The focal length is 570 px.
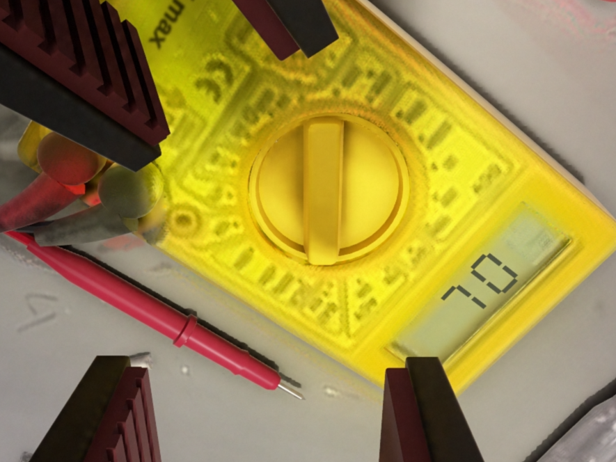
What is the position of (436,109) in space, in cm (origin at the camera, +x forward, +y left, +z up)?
(12.0, -2.7, 2.6)

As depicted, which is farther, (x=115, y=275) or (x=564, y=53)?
(x=115, y=275)

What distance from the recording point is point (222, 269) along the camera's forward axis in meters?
0.136

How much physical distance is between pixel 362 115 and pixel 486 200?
0.035 m

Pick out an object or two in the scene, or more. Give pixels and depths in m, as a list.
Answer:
- red multimeter probe [143, 301]: 0.159 m

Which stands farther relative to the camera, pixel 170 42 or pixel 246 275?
pixel 246 275

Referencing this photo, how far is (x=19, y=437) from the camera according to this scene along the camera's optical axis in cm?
18.8

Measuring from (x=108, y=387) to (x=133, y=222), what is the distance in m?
0.056

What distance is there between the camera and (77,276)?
0.154 metres

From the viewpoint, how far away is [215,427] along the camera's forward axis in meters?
0.187

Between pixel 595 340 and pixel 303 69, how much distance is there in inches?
4.93

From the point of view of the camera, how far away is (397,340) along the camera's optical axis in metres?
0.147

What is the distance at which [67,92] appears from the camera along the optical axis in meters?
0.062

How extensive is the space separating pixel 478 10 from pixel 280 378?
0.377 feet

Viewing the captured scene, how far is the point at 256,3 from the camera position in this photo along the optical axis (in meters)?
0.062

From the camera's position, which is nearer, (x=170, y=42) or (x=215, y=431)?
(x=170, y=42)

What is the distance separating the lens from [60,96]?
2.42 inches

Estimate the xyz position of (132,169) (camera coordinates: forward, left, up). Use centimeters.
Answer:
(7.6, 2.3, 0.8)
